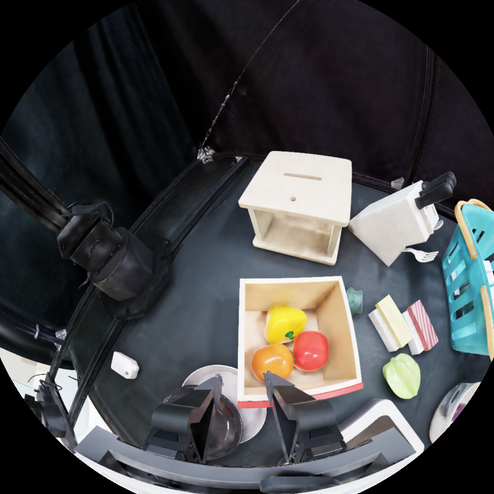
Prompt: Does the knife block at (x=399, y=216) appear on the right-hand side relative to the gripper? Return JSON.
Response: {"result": true}

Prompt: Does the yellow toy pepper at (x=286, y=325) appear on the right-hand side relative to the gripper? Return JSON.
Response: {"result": true}

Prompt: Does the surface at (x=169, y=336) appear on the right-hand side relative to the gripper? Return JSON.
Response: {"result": false}

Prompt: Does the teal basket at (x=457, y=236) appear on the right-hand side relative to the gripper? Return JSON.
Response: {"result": true}

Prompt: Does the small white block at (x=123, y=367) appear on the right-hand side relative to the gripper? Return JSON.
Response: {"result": false}

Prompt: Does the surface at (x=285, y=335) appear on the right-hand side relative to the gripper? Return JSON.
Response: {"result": true}

